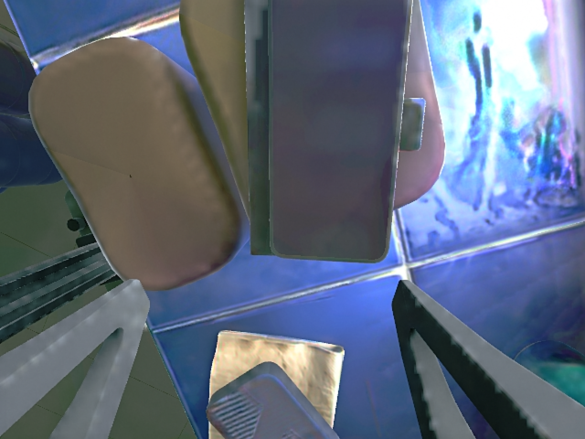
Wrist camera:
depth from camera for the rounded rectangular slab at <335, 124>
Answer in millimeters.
145 millimeters
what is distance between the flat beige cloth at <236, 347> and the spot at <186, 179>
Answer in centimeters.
20.7 centimeters
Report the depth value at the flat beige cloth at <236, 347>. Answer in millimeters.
299 millimeters
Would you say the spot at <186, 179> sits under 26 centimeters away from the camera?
yes
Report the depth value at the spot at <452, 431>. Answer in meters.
0.069 meters
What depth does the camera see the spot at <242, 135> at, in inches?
6.5 inches
